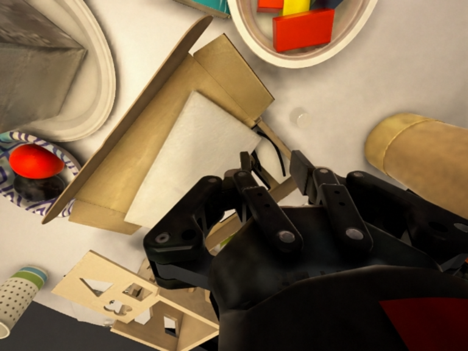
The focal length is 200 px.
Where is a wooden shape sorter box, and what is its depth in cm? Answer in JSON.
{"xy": [173, 303], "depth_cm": 30.1}
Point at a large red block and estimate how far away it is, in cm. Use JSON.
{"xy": [292, 35], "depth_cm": 21.8}
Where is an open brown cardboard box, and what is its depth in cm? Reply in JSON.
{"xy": [237, 94], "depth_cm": 23.7}
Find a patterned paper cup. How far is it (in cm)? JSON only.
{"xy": [31, 281], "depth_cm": 44.7}
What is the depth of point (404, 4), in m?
0.25
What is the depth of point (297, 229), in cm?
8.5
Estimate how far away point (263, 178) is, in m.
0.33
